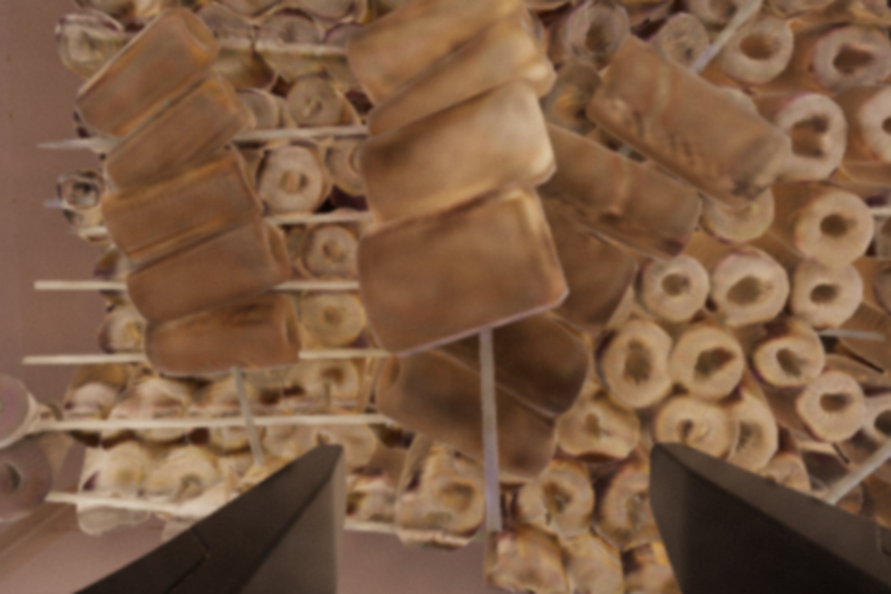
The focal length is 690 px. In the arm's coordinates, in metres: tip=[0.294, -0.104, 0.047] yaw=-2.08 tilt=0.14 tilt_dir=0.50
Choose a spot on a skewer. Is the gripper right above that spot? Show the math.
Skewer: pixel (175, 108)
Where the gripper would land: (499, 382)
Error right in the picture ~ -0.082 m
Error up in the picture ~ 0.065 m
Picture right, in the arm's axes = (cos(yaw), sin(yaw)) = (cos(-2.08), sin(-2.08)) = (-0.487, -0.873)
Picture up, in the arm's axes = (-sin(yaw), cos(yaw)) = (0.873, -0.487)
Move = error right * picture right + error up * picture up = -0.082 * (-0.487, -0.873) + 0.065 * (0.873, -0.487) = (0.097, 0.040) m
Target = tip + move = (0.294, -0.104) + (0.097, 0.040) = (0.391, -0.064) m
Length of the move = sqrt(0.097**2 + 0.040**2) = 0.105 m
Lined up (within 0.02 m)? 0.105 >= 0.02, so no
